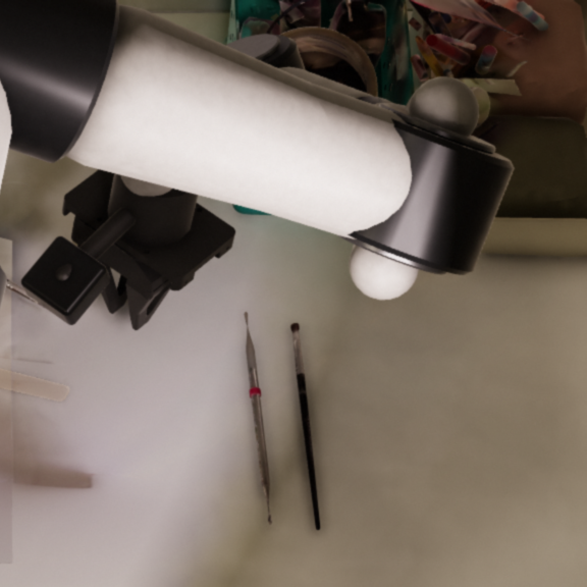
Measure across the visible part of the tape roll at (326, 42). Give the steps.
Physical size: about 6.8 cm
Edge pixels: (297, 28), (375, 76)
Apparent size = sqrt((375 - 297)^2 + (76 - 28)^2) = 92 px
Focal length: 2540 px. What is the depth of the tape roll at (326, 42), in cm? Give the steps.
Distance from the camera = focal length * physical size / apparent size = 2540 * 6.8 / 92 = 187.7 cm
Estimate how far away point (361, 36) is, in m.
1.914
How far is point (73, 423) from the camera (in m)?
1.764
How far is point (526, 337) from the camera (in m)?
1.829
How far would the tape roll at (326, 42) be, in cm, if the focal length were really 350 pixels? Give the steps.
Distance from the camera = focal length * physical size / apparent size = 350 * 6.8 / 92 = 25.9 cm
